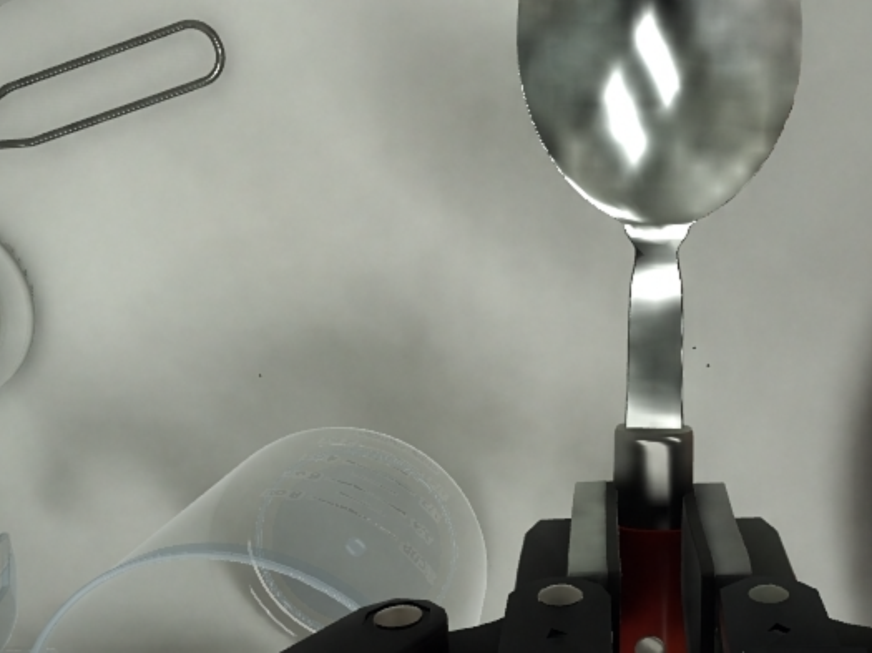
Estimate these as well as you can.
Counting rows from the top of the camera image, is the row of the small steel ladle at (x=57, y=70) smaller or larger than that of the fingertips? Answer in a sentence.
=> The row number is smaller for the small steel ladle at (x=57, y=70).
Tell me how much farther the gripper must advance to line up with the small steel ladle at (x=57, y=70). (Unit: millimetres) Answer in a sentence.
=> The forward offset of the small steel ladle at (x=57, y=70) from the gripper's fingertips along the tool axis is 105 mm.
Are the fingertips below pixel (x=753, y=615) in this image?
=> No.
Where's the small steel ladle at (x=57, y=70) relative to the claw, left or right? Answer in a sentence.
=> With respect to the fingers, the small steel ladle at (x=57, y=70) is located on the left.
